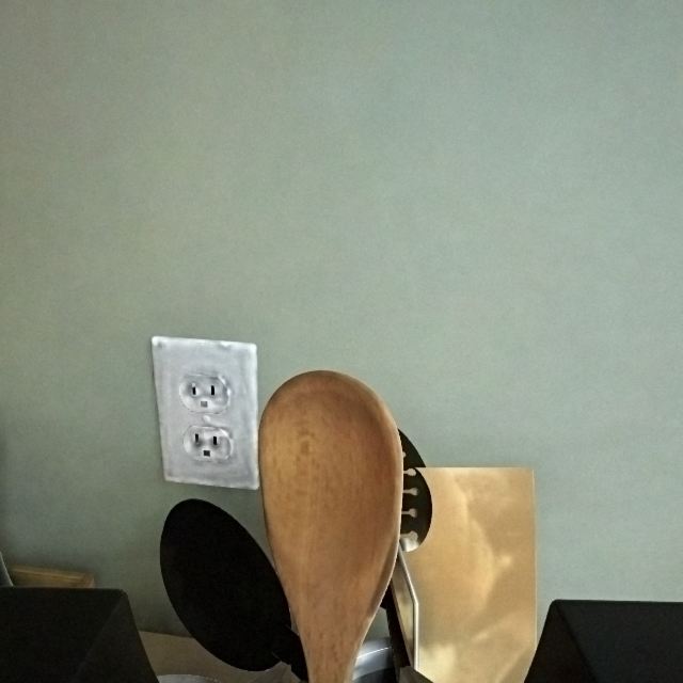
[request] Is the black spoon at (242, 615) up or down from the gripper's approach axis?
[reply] Down.
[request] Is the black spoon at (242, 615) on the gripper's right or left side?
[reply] Left.
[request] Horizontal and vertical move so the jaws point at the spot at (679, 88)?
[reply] 15.6 centimetres to the right, 15.2 centimetres up.
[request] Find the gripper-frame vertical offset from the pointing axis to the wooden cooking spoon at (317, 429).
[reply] 2.0 centimetres up.
